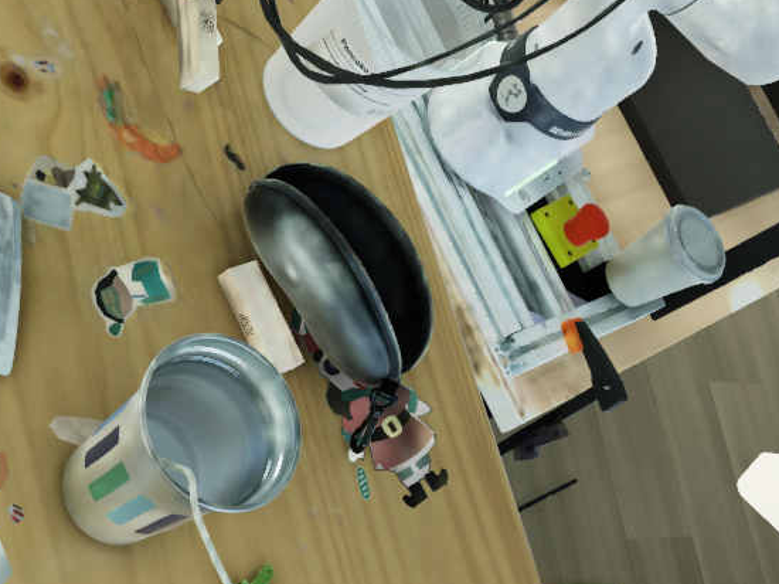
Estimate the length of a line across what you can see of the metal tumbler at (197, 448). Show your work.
Physical span ≈ 13.5 cm
Opposite edges: (115, 544), (271, 362)
Span in pixels = √((271 - 115)² + (544 - 362)²) = 240 px
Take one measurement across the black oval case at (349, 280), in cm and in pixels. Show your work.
Physical span ≈ 16.7 cm
Opposite edges: (294, 163), (399, 383)
Span in pixels = √((399 - 294)² + (383 - 163)²) = 244 px
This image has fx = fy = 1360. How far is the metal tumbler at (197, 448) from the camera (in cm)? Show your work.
Distance from the camera = focal length × physical span / span in pixels = 1360 × 13.5 / 240 = 76.5 cm
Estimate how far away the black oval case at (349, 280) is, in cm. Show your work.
Distance from the camera = focal length × physical span / span in pixels = 1360 × 16.7 / 244 = 93.1 cm
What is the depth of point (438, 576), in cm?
90.6
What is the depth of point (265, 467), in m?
0.732
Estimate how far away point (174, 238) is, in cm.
88.7
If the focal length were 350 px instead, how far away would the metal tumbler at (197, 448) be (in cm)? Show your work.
Distance from the camera = focal length × physical span / span in pixels = 350 × 13.5 / 240 = 19.7 cm
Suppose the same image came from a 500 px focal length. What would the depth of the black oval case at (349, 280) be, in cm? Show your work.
Distance from the camera = focal length × physical span / span in pixels = 500 × 16.7 / 244 = 34.2 cm
